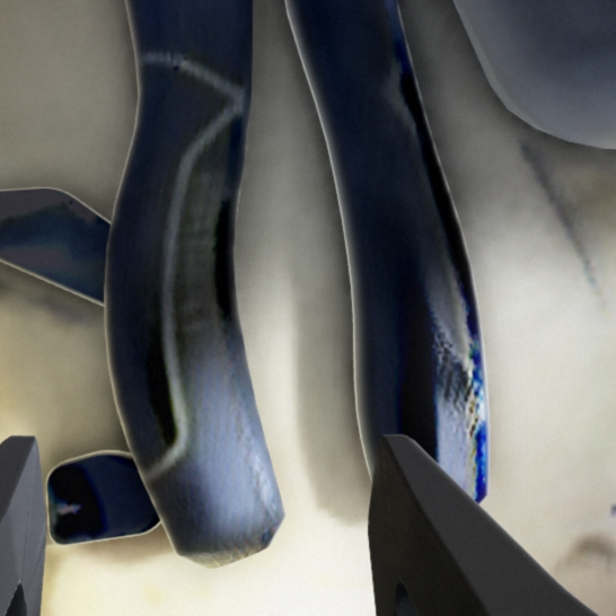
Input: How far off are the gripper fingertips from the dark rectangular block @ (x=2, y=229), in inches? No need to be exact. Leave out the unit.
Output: 3
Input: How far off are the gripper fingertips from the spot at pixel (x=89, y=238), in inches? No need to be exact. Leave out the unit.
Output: 3
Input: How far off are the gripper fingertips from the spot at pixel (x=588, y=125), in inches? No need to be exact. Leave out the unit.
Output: 4
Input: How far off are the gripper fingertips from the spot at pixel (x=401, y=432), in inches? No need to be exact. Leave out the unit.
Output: 3
